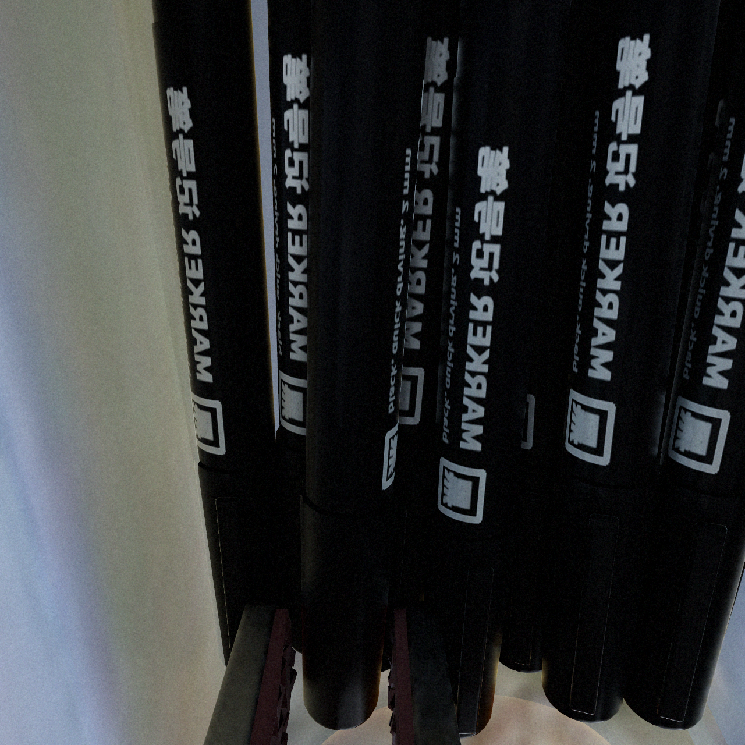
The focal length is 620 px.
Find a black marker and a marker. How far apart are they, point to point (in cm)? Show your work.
Black marker: pixel (363, 292), depth: about 7.8 cm
Marker: pixel (640, 75), depth: about 7.3 cm
Offset in the image plane: about 4.1 cm
Depth offset = 7.8 - 7.3 = 0.5 cm
Distance = sqrt(offset in the image plane^2 + depth offset^2) = sqrt(4.1^2 + 0.5^2) = 4.1 cm
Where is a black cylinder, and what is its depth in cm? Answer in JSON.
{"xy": [344, 623], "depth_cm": 9.8}
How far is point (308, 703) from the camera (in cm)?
11.0
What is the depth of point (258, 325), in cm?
9.8
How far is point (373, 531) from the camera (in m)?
0.09
